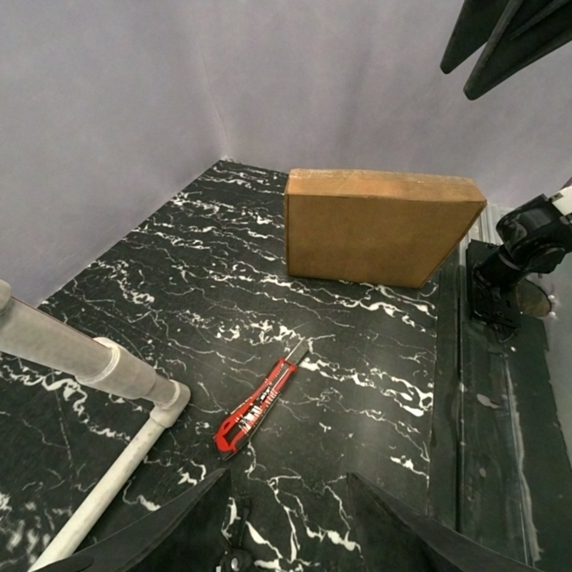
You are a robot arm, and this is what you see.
camera-to-pixel x=509, y=359 distance: 33.9 cm
the brown box at x=320, y=208 depth value: 31.3 cm
spatial distance pixel x=570, y=424 to the brown box at x=320, y=208: 44.9 cm
